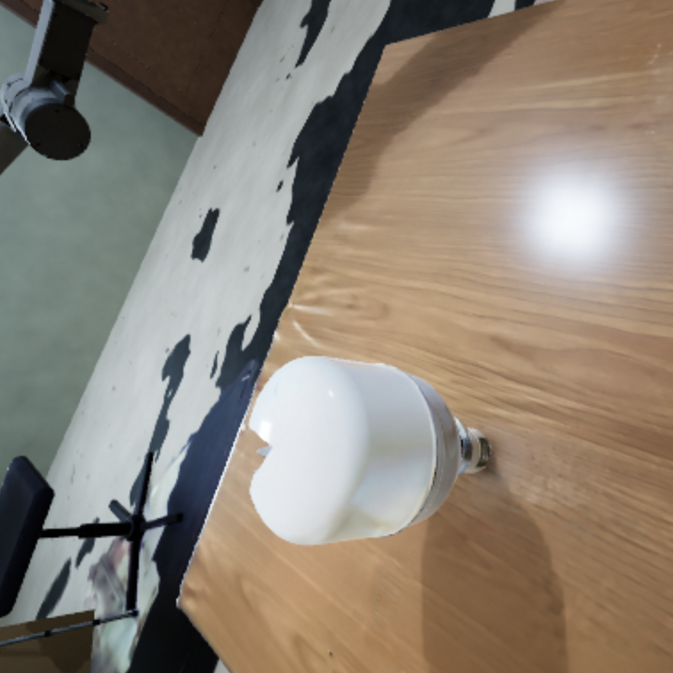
1. From this vantage point, how far off is the white led bulb at (x=364, y=438) in cm? Roughly is fine. Write numbers in words.
twenty centimetres
2. How far off is point (x=527, y=66) from point (x=346, y=389) in cm? Roughly is fine. Write numbers in words.
thirty-eight centimetres
3. please estimate depth for point (x=568, y=123)
Measure in cm. Roughly is fine. Write numbers in words.
thirty-five centimetres
